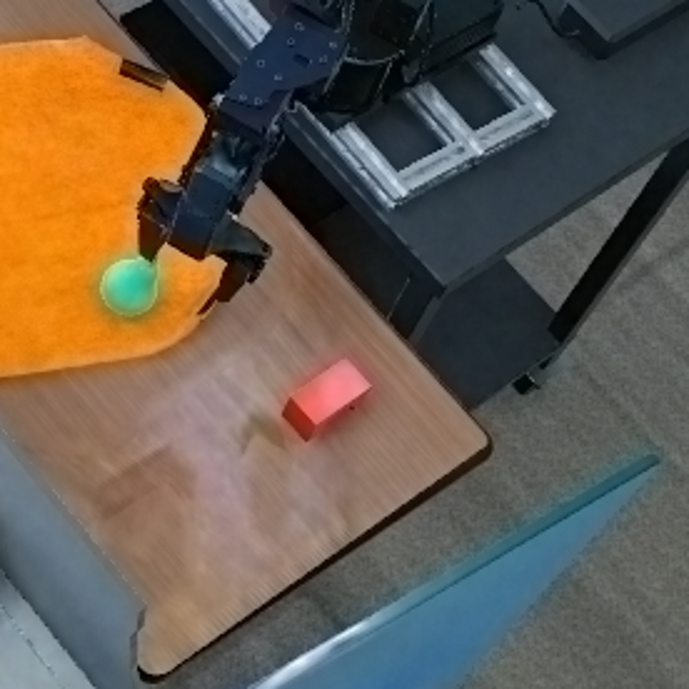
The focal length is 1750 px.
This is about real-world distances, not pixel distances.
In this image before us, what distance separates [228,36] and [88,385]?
1.360 ft

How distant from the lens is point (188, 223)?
1.151m

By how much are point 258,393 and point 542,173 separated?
0.394m

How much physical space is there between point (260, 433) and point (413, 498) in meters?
0.121

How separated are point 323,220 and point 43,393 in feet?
2.916

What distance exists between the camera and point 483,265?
58.42 inches

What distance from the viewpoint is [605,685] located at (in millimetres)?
2037

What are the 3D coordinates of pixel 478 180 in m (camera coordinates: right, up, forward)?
(0.114, 0.140, 1.522)

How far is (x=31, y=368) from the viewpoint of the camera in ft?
4.091

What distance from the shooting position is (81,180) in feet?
4.415

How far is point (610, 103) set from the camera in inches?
63.44

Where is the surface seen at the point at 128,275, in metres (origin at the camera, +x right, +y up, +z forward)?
(-0.156, 0.050, 1.263)

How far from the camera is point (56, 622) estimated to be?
1230 mm

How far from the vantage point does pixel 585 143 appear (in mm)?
1578
